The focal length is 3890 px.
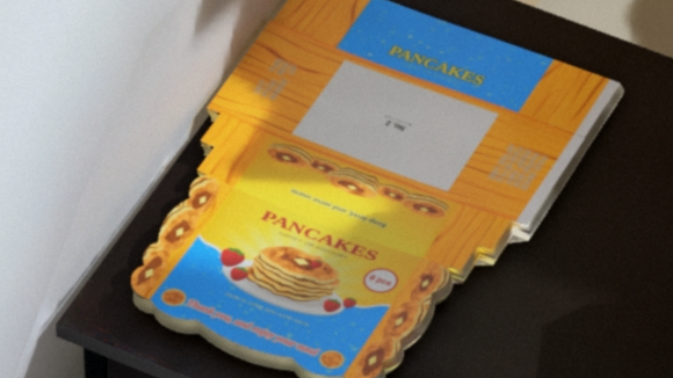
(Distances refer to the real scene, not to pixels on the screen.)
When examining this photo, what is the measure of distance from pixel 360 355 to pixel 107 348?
7.70 inches

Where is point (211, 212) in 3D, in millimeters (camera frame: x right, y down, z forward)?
(-98, 19, 3065)

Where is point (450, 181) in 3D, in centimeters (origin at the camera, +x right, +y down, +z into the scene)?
(9.1, -0.6, 309.5)

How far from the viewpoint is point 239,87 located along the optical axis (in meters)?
3.159

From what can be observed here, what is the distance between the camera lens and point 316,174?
309.9cm

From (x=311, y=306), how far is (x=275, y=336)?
4.4 centimetres

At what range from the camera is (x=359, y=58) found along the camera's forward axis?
3.191 meters

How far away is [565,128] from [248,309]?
1.061 feet

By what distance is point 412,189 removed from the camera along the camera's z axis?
10.136 feet

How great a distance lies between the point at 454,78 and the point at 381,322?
278 millimetres

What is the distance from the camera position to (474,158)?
10.211 feet

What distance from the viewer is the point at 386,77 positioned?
317.7 cm

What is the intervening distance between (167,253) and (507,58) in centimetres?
35.5

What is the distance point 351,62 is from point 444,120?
10.1 centimetres

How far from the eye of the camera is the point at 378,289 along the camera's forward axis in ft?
9.886

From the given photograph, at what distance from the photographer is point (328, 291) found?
9.882 feet

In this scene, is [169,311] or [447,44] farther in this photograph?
[447,44]

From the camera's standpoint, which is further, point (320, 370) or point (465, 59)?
point (465, 59)

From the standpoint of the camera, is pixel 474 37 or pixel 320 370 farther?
pixel 474 37

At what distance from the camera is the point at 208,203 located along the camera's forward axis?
306.9 cm

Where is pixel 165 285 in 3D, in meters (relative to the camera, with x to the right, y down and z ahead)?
(-0.132, 0.075, 3.006)
